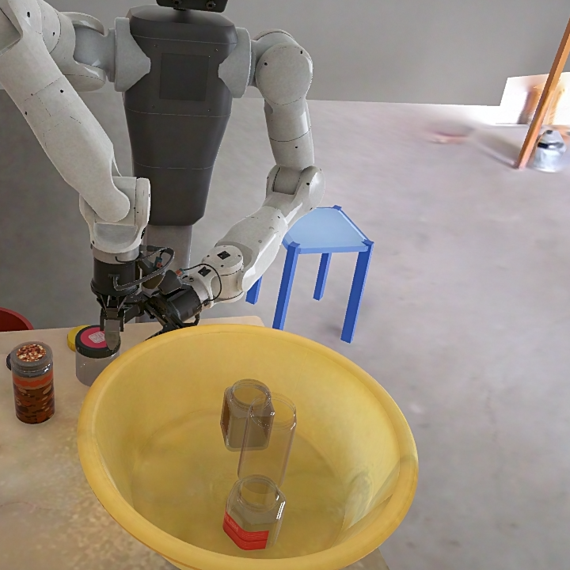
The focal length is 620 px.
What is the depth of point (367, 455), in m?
0.953
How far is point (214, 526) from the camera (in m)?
0.901
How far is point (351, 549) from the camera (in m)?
0.731
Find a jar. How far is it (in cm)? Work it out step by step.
Pixel: (28, 404)
Endpoints: (13, 395), (54, 391)
Size in the image = sqrt((54 - 13)^2 + (395 - 391)^2) = 41 px
Actual size ≈ 6.4 cm
Distance = focal length * actual size / size in the image = 620 * 6.4 / 41 = 96.8 cm
